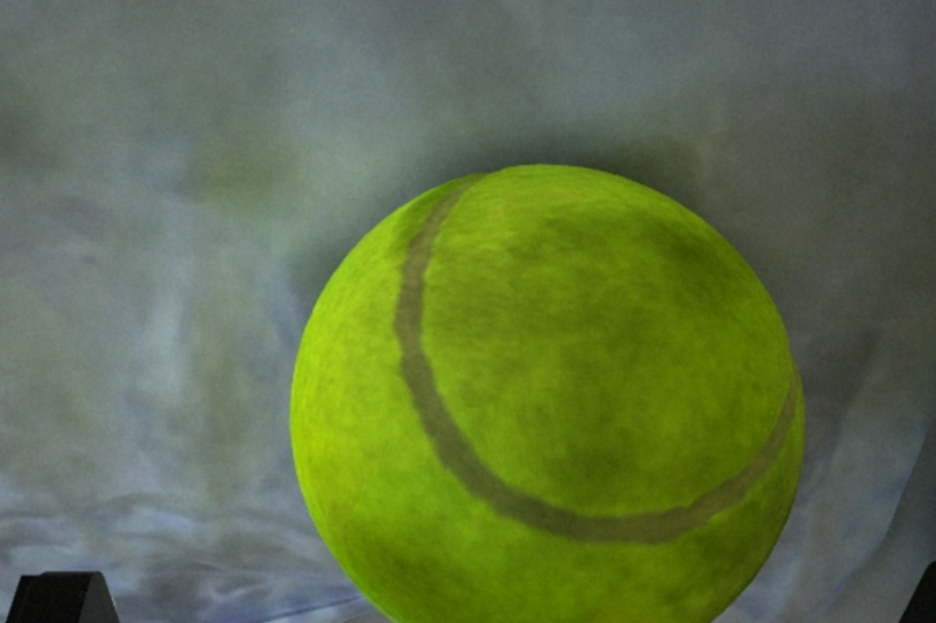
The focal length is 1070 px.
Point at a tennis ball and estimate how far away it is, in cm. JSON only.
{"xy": [538, 321], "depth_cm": 10.9}
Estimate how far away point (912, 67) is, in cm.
14.0
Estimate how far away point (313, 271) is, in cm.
15.9
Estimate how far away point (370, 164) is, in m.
0.146
